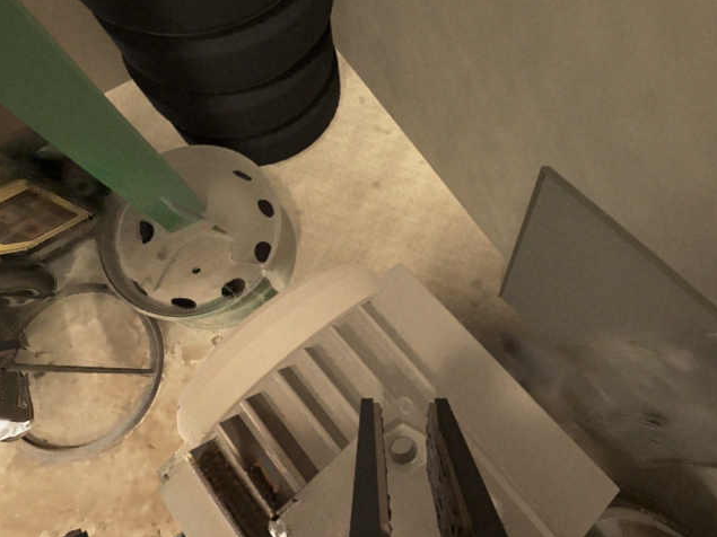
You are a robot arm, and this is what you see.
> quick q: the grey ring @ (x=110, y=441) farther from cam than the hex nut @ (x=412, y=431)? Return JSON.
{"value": true}
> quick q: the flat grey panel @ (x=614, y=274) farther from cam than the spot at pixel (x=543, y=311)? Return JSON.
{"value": false}
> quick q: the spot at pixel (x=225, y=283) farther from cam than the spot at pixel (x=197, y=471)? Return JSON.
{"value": true}
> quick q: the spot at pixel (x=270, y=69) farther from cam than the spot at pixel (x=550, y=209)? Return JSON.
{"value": true}
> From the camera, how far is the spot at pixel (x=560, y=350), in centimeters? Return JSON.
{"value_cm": 133.9}
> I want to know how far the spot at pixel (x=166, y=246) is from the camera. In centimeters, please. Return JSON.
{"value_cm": 120.2}
